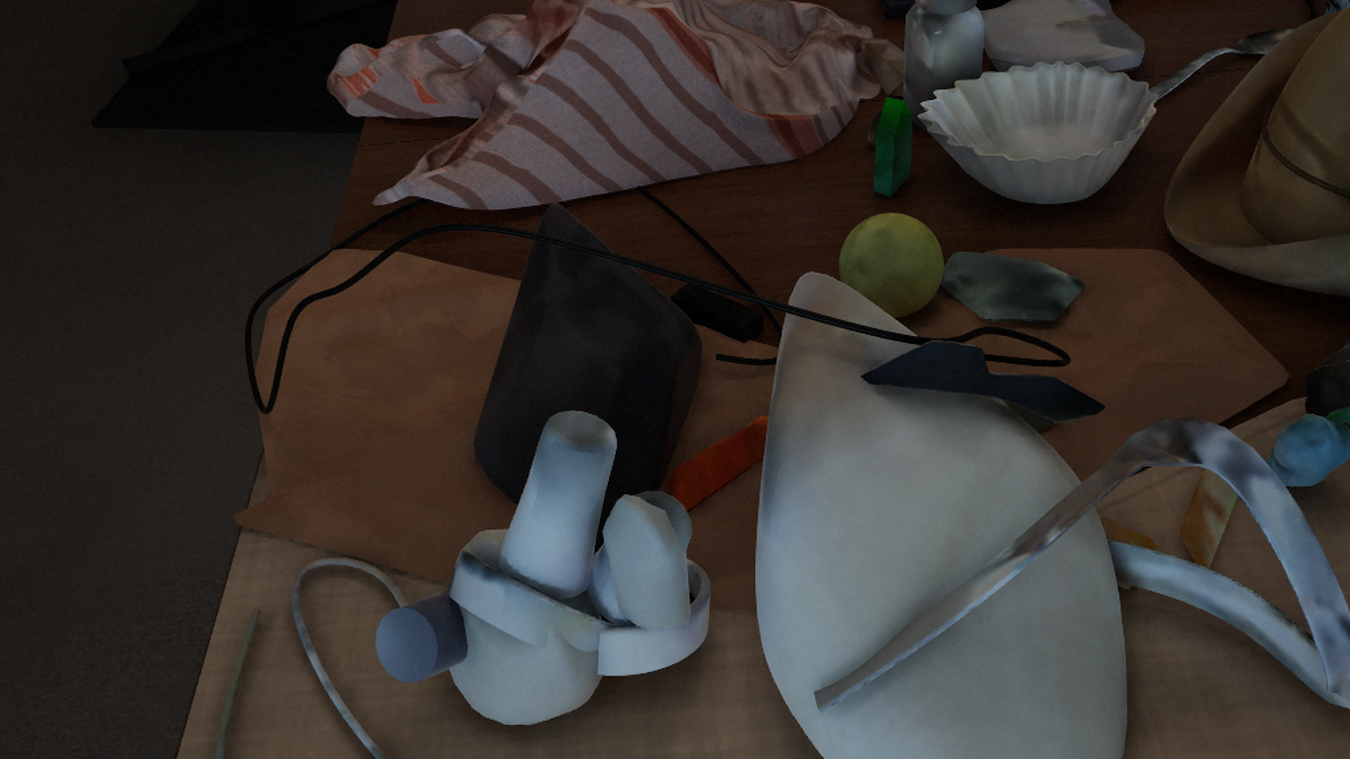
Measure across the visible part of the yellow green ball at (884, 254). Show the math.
Real size ≈ 6.3 cm
Edges: (851, 231), (937, 290)
Size in the image = sqrt((937 - 851)^2 + (290 - 231)^2) = 104 px
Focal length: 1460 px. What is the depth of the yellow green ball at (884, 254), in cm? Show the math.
Depth = focal length * real size / size in the image = 1460 * 6.3 / 104 = 88.4 cm
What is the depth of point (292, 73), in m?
2.93
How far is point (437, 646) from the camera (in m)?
0.65
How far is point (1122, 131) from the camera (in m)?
1.03
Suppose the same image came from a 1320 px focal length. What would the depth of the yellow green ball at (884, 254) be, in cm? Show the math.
Depth = focal length * real size / size in the image = 1320 * 6.3 / 104 = 80.0 cm
